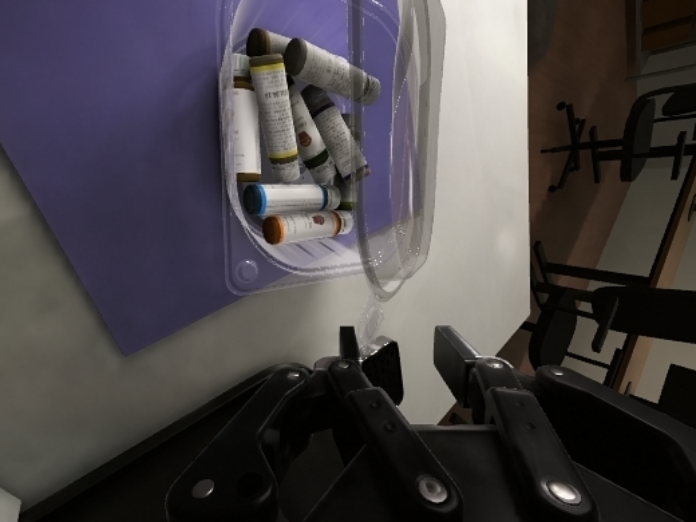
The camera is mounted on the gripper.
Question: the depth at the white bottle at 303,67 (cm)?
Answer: 20.4 cm.

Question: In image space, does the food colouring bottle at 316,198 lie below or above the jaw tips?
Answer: Above.

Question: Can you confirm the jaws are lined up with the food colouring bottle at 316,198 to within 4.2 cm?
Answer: No.

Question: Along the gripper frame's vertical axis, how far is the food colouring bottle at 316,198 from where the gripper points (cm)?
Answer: 7.3 cm up.

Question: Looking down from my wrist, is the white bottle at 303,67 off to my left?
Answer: Yes.

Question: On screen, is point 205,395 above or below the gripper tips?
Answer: Below.

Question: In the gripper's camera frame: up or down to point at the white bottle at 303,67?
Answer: Up.

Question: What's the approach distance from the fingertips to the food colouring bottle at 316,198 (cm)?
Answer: 9.8 cm.

